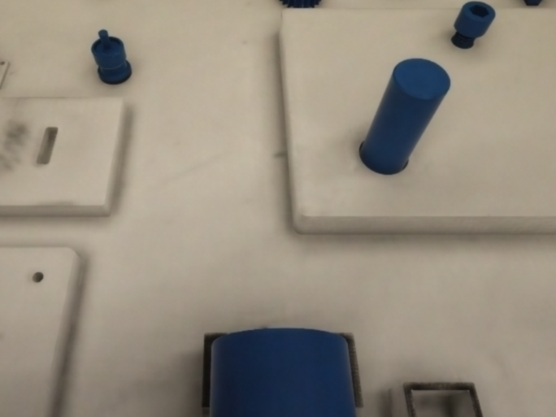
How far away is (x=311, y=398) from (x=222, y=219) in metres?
0.077

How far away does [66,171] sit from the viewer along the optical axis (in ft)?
0.482

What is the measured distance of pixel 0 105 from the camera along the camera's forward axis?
159mm

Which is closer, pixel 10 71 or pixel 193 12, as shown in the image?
pixel 10 71

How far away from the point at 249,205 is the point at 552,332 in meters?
0.103

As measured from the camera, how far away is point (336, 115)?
0.534 ft

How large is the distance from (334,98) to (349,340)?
92 mm

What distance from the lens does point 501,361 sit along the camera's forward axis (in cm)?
13.8

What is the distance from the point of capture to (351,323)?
5.48 inches

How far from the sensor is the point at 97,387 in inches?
4.83

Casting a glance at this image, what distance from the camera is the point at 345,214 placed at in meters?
0.142

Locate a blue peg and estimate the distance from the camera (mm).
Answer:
[401,111], 127 mm

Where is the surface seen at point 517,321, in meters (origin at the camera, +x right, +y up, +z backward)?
(0.074, -0.035, -0.145)

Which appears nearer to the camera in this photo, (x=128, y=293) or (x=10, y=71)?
(x=128, y=293)

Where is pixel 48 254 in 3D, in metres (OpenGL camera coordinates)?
(-0.073, -0.015, -0.131)

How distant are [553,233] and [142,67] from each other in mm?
173

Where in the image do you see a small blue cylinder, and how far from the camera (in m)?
[467, 18], 0.174 m

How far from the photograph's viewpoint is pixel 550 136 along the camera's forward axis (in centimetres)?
16.6

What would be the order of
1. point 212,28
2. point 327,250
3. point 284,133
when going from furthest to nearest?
point 212,28
point 284,133
point 327,250
